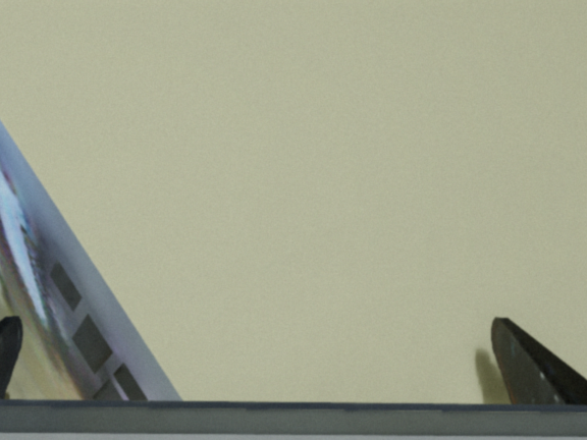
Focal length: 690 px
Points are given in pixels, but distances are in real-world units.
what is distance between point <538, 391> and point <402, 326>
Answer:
about 0.061 meters
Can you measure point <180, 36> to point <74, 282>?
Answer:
about 0.075 meters
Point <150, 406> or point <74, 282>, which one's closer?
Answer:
point <150, 406>
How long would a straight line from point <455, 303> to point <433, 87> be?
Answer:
about 0.072 meters
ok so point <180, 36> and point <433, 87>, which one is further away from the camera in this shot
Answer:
point <433, 87>
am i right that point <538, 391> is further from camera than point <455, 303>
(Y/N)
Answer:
N
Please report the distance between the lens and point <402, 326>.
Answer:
about 0.185 meters
